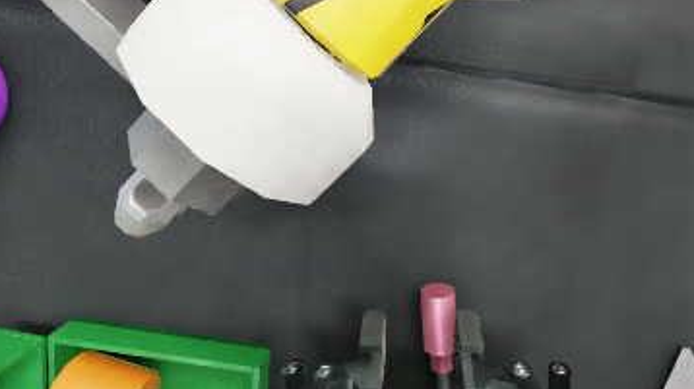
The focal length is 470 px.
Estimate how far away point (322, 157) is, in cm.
8.3
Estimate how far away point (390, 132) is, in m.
0.20
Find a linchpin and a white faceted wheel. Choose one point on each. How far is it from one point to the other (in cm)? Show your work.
Linchpin: pixel (433, 312), depth ≈ 19.3 cm
White faceted wheel: pixel (243, 88), depth ≈ 7.2 cm
Difference across the image ≈ 8.6 cm
Depth difference = 19.3 - 7.2 = 12.1 cm
Straight-line distance = √(difference across the image² + depth difference²) = √(8.6² + 12.1²) = 14.8 cm
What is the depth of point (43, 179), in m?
0.21
